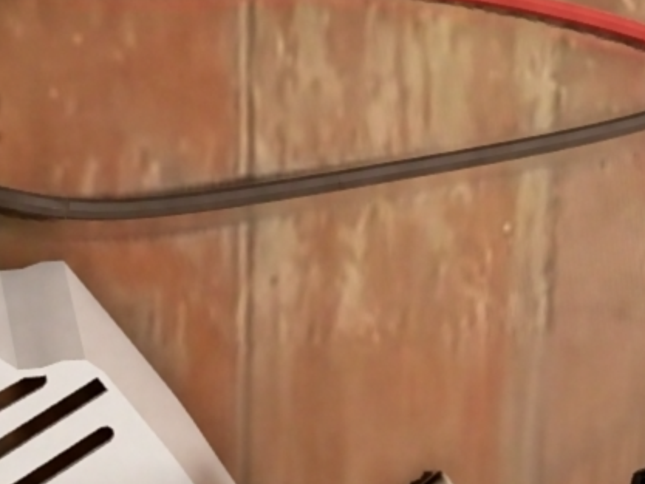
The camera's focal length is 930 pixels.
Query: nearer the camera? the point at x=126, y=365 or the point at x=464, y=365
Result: The point at x=126, y=365 is nearer.
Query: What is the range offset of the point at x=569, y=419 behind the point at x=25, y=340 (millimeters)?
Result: It's 59 millimetres deeper.
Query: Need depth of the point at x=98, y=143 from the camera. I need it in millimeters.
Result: Around 160 millimetres.
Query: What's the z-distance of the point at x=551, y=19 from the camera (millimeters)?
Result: 181 millimetres.
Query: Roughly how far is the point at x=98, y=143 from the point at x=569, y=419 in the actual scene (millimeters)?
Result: Approximately 112 millimetres.
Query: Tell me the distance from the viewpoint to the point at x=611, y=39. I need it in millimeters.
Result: Around 189 millimetres.
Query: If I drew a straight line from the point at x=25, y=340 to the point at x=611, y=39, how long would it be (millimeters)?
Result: I'd say 125 millimetres.
